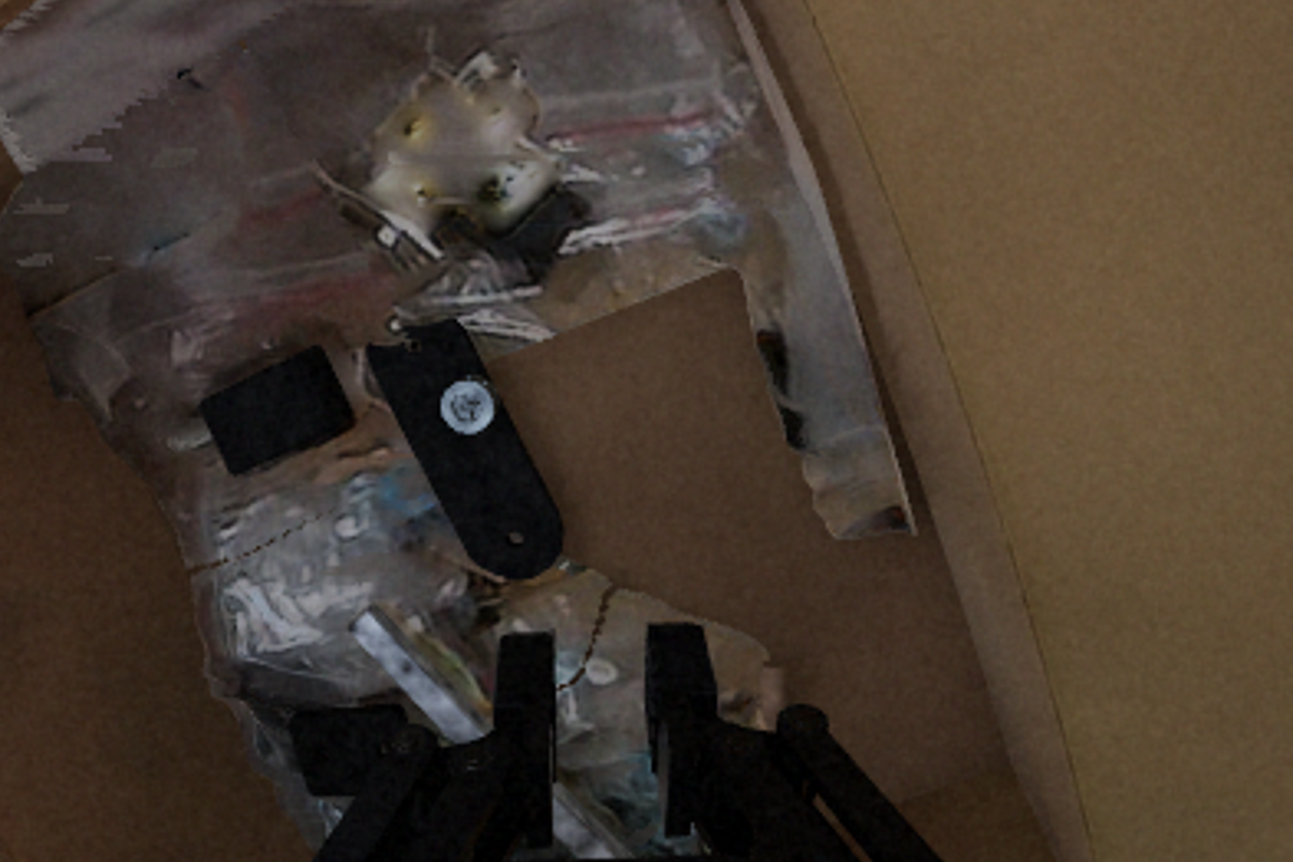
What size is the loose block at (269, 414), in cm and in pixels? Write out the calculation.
Physical size ≈ 4.0 cm
Opposite edges: (214, 441), (338, 381)
Size in the image = √((338 − 214)² + (441 − 381)²) = 138 px
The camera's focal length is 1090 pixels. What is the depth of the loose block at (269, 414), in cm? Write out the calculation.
Distance from the camera = focal length × physical size / size in the image = 1090 × 4.0 / 138 = 31.6 cm
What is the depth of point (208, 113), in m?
0.281
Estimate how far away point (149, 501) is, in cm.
33.7
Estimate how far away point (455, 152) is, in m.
0.287
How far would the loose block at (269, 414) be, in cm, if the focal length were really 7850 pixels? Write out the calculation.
Distance from the camera = focal length × physical size / size in the image = 7850 × 4.0 / 138 = 227.5 cm
